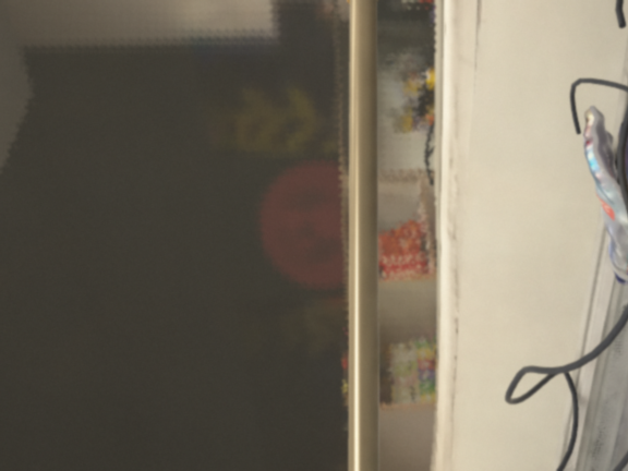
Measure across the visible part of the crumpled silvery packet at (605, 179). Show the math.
Real size ≈ 11.1 cm
Opposite edges: (591, 105), (625, 285)
Apparent size = √((625 - 591)² + (285 - 105)²) = 183 px
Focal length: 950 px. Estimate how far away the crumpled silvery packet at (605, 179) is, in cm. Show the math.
Distance from the camera = focal length × real size / apparent size = 950 × 11.1 / 183 = 57.6 cm
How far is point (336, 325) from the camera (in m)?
0.92
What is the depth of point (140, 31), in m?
0.70
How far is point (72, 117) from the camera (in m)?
0.74
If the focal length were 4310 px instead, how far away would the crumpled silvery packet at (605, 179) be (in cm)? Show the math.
Distance from the camera = focal length × real size / apparent size = 4310 × 11.1 / 183 = 261.4 cm
